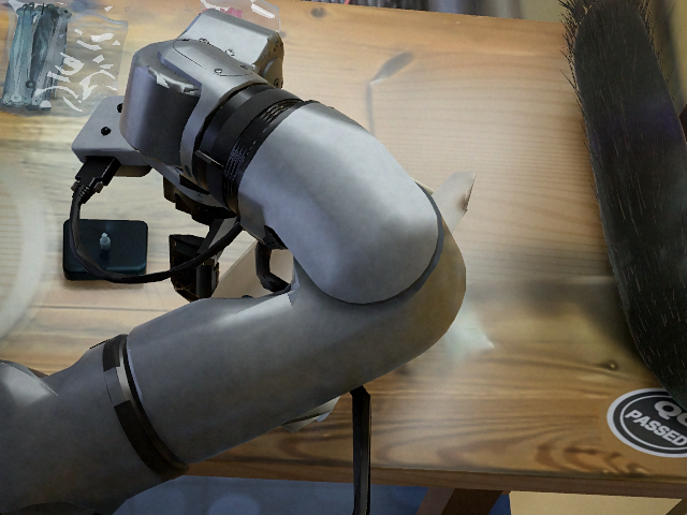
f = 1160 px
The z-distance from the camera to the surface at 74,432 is 48.1 centimetres.
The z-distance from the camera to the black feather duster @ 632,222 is 85.7 centimetres.
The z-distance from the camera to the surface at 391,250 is 47.2 centimetres.
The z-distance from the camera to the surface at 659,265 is 83.7 centimetres.
